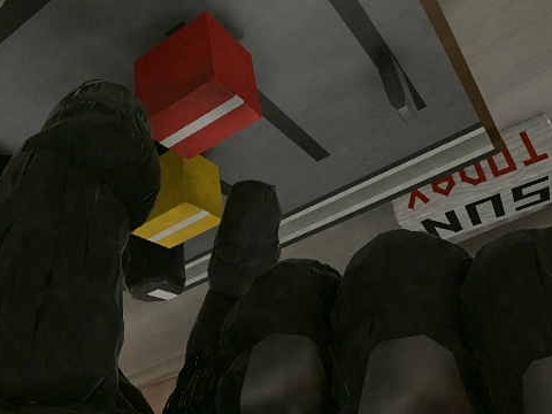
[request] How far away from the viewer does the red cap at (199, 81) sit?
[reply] 11.0cm.
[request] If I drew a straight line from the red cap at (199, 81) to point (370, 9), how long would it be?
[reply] About 5.3cm apart.
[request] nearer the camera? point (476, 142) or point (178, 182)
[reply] That would be point (178, 182).
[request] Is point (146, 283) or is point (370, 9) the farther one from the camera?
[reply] Point (146, 283) lies farther out.
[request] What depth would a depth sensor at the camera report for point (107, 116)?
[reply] Somewhere near 8.1cm.
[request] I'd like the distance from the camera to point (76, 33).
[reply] 12.5cm or so.
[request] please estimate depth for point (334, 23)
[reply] Its depth is about 13.3cm.
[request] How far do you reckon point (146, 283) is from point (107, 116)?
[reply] Somewhere around 12.1cm.
